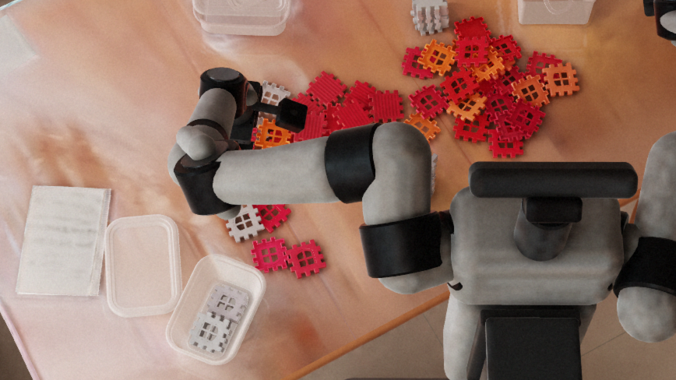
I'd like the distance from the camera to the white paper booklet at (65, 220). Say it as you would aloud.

two hundred forty-four centimetres

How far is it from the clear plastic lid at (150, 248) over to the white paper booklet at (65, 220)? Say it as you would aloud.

fourteen centimetres

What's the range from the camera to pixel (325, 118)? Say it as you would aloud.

two hundred fifty-two centimetres

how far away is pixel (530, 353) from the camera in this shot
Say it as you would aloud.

one hundred eighty-six centimetres

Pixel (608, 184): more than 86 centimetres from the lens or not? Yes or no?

yes

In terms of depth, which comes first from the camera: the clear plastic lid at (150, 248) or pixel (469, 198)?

pixel (469, 198)

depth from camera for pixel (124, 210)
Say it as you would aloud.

two hundred forty-six centimetres

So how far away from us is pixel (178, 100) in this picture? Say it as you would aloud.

two hundred fifty-five centimetres

